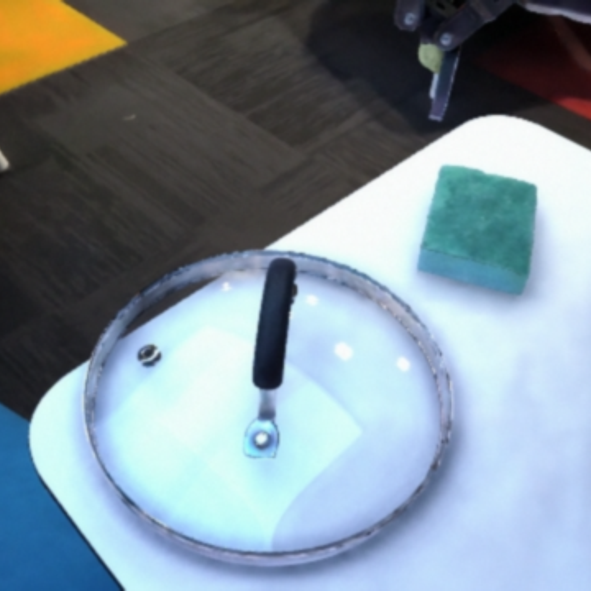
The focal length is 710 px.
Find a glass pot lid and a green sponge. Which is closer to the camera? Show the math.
Glass pot lid: pixel (224, 376), depth: about 30.7 cm
Green sponge: pixel (473, 217), depth: about 40.8 cm
Depths: 30.7 < 40.8
Answer: glass pot lid
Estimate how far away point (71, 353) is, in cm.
109.6
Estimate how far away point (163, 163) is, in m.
1.424
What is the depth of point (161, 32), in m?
1.766
